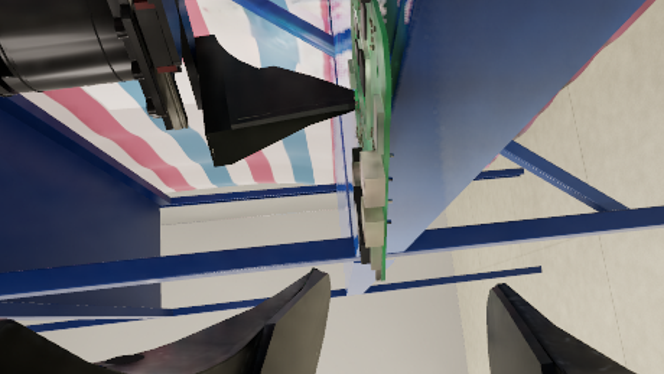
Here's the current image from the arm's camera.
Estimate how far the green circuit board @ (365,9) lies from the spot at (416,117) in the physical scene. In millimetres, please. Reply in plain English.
Roughly 38 mm.
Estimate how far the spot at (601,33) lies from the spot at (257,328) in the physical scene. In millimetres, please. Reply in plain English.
Roughly 110 mm.
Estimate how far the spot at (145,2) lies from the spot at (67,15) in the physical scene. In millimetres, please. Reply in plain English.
Roughly 45 mm.
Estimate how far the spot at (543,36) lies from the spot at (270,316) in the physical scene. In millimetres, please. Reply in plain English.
Roughly 95 mm.
